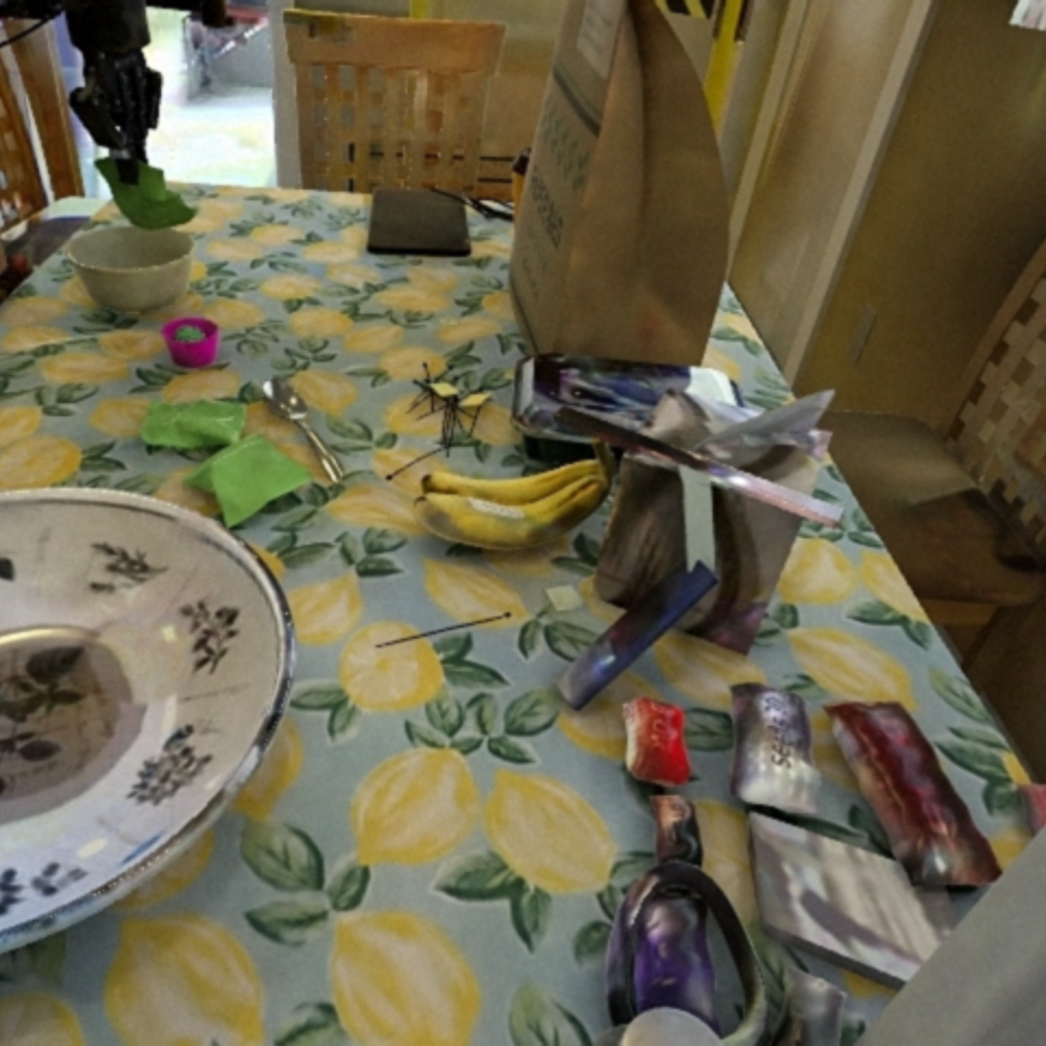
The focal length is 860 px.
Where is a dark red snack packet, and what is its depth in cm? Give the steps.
Pixel: (901, 752)
Endpoints: (876, 811), (943, 773)
Size in pixels = √((943 − 876)² + (811 − 773)²) = 77 px
Physical size ≈ 4.7 cm
Distance = focal length × physical size ÷ size in pixels = 860 × 4.7 ÷ 77 = 52.5 cm
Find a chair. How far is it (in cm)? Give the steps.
Pixel: (301, 27)
Endpoints: (296, 99), (485, 111)
Size in pixels = √((485 − 296)² + (111 − 99)²) = 189 px
Physical size ≈ 37.2 cm
Distance = focal length × physical size ÷ size in pixels = 860 × 37.2 ÷ 189 = 169.3 cm
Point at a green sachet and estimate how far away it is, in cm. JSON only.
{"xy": [153, 197], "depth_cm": 89.8}
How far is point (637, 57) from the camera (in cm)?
74.2
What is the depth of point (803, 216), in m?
2.307
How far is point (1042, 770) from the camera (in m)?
1.312
